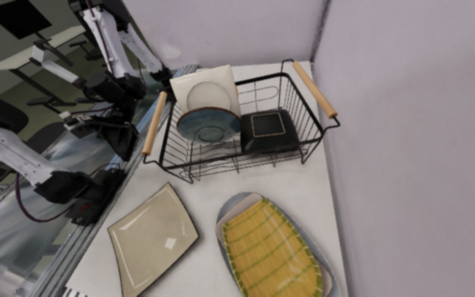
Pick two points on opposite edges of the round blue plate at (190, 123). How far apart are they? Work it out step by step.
Real span ≈ 20.5 cm
Opposite edges: (176, 125), (241, 125)
Span in the image = 241 − 176 = 65 px
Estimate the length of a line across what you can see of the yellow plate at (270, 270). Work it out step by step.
Real span ≈ 16.8 cm
Opposite edges: (233, 274), (304, 241)
Span in the image = √((304 − 233)² + (274 − 241)²) = 78 px
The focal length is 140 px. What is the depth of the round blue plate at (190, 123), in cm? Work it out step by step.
Depth = focal length × real span / span in the image = 140 × 20.5 / 65 = 44.2 cm
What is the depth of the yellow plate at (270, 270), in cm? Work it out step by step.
Depth = focal length × real span / span in the image = 140 × 16.8 / 78 = 30.2 cm
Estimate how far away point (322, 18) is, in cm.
66.0
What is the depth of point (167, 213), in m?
0.442
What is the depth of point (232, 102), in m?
0.520
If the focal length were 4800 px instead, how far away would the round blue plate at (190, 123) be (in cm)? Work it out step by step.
Depth = focal length × real span / span in the image = 4800 × 20.5 / 65 = 1513.8 cm
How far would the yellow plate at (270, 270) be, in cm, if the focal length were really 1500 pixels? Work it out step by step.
Depth = focal length × real span / span in the image = 1500 × 16.8 / 78 = 323.1 cm
